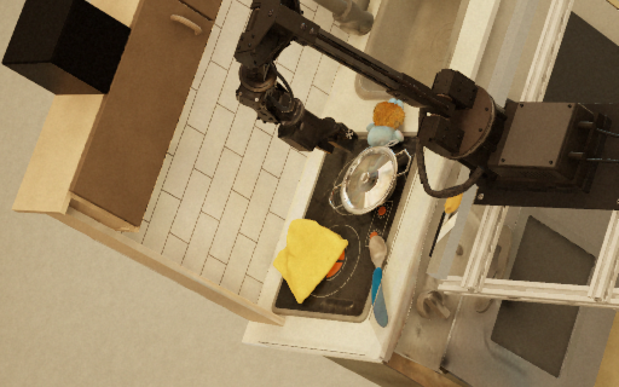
How far back from the lens is the utensil (metres)? Just the number. 2.86
What is the distance between the camera and the metal pot lid near column 371, row 180 (metres)? Just the number. 2.88
I'm curious how wide the silver pot near column 343, row 194 is. Use metres. Just the number. 0.10
How far off is the yellow cloth near column 307, row 267 from whoever took this picture (metres)? Just the number. 2.92
